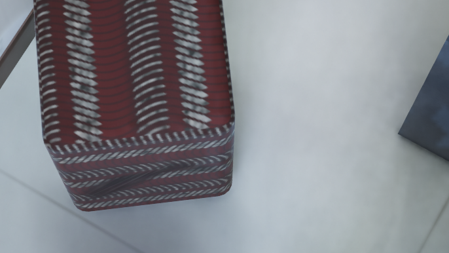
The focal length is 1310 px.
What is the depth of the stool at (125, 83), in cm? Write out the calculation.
True span ≈ 27.3 cm
Endpoints: (39, 93), (230, 72)
Span in the image = √((230 - 39)² + (93 - 72)²) = 192 px
Distance from the camera = focal length × true span / span in the image = 1310 × 27.3 / 192 = 186.3 cm
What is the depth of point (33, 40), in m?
2.37
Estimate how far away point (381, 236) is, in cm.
227.3
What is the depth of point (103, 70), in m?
1.86
